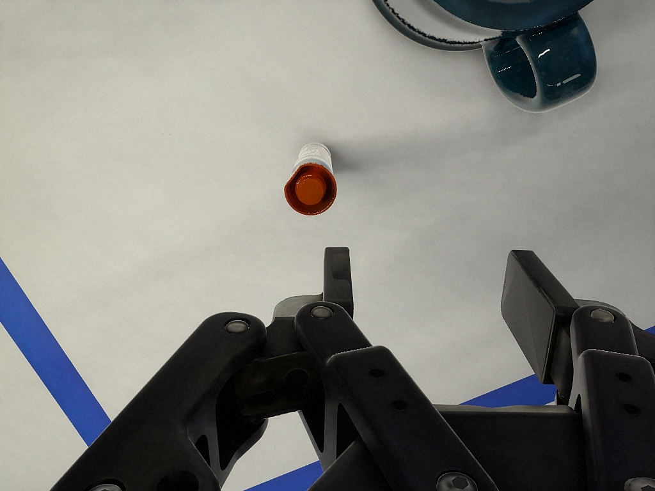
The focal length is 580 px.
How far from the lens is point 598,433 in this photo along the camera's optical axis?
3.46 inches

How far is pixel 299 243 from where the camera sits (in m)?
0.33

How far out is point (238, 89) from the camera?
1.000ft

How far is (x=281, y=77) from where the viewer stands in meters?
0.30

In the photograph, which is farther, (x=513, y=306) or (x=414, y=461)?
(x=513, y=306)

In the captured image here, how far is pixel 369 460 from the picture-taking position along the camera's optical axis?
0.295ft

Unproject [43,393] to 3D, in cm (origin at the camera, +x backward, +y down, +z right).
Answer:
(-35.9, 9.2, -17.7)

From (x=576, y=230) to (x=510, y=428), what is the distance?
26.1 centimetres

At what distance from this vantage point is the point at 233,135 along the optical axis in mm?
312

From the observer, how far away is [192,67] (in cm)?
30.1

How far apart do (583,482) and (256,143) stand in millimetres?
256

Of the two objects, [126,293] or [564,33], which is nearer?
[564,33]

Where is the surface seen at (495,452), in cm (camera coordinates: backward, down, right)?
(-9.2, 3.3, 2.7)

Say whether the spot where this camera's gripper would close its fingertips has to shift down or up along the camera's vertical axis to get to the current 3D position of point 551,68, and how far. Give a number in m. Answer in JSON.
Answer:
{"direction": "up", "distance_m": 0.077}

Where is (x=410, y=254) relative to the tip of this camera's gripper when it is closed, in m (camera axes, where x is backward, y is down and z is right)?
(-0.157, -0.004, 0.018)

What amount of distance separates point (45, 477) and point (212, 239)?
202 millimetres

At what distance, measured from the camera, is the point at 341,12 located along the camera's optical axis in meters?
0.29

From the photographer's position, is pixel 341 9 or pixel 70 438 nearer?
pixel 341 9

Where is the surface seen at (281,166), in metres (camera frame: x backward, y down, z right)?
(-0.317, -0.044, -0.026)

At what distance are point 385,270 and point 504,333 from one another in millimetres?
84

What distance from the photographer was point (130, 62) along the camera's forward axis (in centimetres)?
30.0

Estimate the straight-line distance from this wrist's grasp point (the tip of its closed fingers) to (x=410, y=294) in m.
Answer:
0.17

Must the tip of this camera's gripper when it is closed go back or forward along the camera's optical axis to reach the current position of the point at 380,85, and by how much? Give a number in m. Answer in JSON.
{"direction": "forward", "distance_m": 0.129}

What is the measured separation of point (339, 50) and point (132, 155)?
0.411 feet

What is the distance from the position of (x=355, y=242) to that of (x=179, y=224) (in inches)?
3.96

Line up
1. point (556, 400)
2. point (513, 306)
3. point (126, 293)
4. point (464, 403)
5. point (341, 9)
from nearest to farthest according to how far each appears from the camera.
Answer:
1. point (556, 400)
2. point (513, 306)
3. point (341, 9)
4. point (126, 293)
5. point (464, 403)

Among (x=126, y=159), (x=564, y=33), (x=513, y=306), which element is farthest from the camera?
(x=126, y=159)
